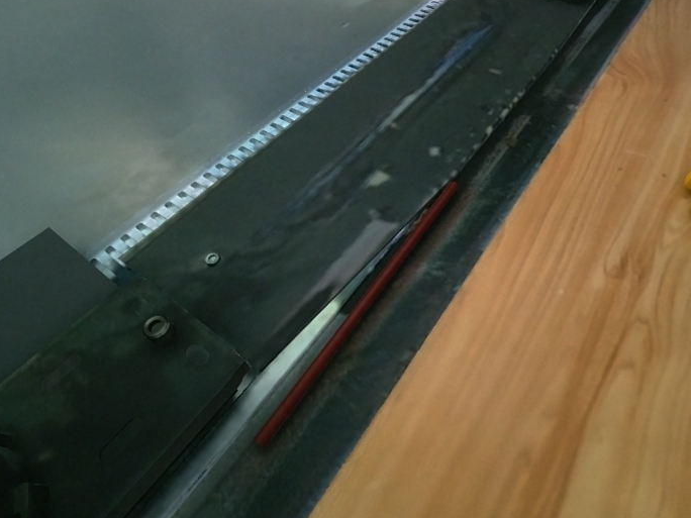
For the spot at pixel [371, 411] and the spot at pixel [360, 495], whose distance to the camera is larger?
the spot at pixel [371, 411]
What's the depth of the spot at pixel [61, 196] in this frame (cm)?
about 23 cm
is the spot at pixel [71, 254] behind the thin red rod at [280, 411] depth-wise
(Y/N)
Y
